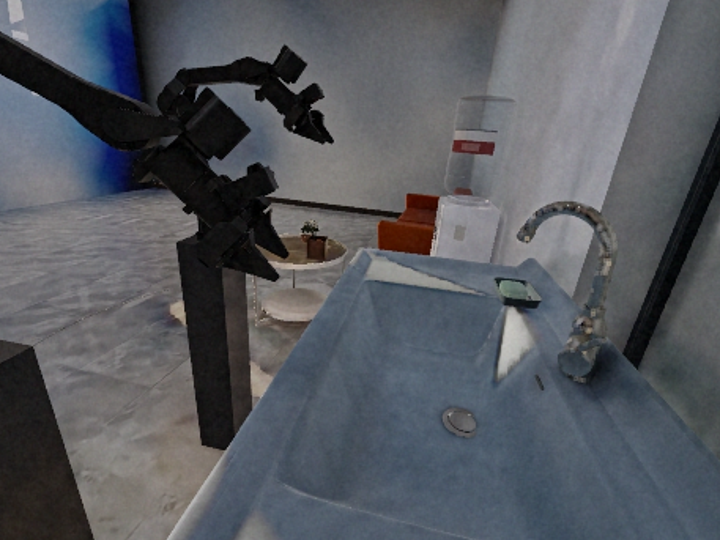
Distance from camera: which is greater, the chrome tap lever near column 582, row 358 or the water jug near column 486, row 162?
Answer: the water jug
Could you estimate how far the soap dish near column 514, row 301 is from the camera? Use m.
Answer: about 0.789 m
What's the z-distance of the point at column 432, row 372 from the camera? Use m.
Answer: about 0.771 m
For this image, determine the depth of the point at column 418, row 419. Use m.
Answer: about 0.637 m
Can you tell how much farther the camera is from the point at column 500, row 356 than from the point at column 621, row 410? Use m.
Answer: about 0.264 m
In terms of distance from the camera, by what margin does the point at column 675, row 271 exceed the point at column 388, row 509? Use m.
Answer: about 0.235 m
